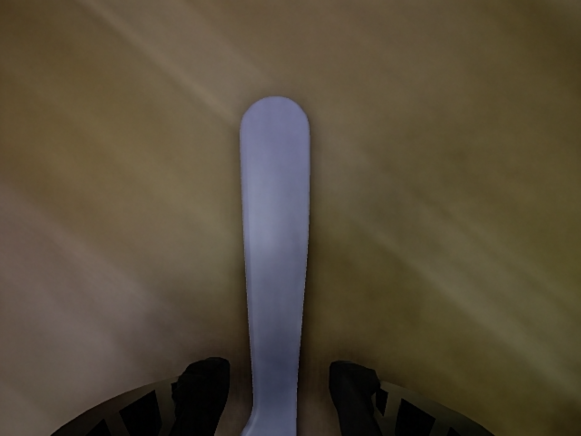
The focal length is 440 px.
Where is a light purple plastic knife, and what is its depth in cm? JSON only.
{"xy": [277, 258], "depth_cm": 12.2}
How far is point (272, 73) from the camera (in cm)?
12.8
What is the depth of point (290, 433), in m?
0.120
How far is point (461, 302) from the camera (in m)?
0.127
